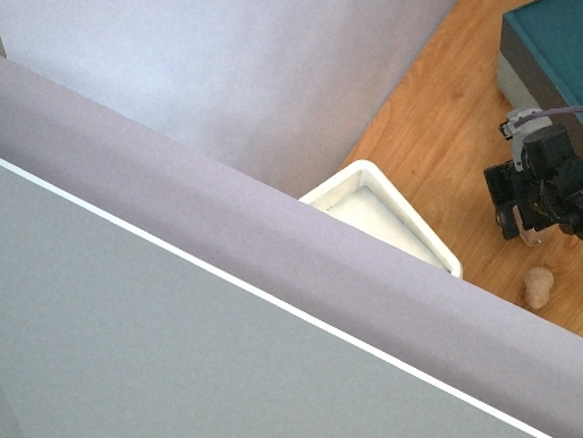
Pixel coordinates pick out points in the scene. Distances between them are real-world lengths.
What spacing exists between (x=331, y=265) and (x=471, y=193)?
1.063 meters

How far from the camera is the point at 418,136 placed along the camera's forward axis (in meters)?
2.334

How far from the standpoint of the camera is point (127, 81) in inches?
64.36

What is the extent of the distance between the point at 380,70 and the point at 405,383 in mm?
1229

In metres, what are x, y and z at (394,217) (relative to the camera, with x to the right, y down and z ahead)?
(0.126, -0.002, 1.978)

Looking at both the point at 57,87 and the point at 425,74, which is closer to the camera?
the point at 57,87

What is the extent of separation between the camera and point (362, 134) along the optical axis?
7.747ft

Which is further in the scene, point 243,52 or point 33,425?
point 243,52

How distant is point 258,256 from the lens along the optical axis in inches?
51.12

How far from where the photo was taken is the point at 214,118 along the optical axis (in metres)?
1.866

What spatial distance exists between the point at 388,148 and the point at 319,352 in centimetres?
118.4

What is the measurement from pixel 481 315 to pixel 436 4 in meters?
1.300

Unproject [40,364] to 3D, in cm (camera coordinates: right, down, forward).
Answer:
(-24.0, 13.9, 154.8)

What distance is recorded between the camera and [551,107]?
220.6 centimetres

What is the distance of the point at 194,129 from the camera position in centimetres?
183.0

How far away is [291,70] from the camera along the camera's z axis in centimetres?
201.0

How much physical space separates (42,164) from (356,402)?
37.6 cm

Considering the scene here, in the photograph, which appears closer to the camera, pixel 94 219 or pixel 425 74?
pixel 94 219

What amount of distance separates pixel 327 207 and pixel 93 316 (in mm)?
662

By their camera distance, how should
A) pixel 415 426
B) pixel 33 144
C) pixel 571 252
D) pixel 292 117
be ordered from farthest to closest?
pixel 571 252, pixel 292 117, pixel 33 144, pixel 415 426

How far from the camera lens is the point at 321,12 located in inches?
79.38

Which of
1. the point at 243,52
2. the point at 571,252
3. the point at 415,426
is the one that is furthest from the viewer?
the point at 571,252

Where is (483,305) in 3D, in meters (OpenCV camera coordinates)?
(0.137, 0.061, 1.154)
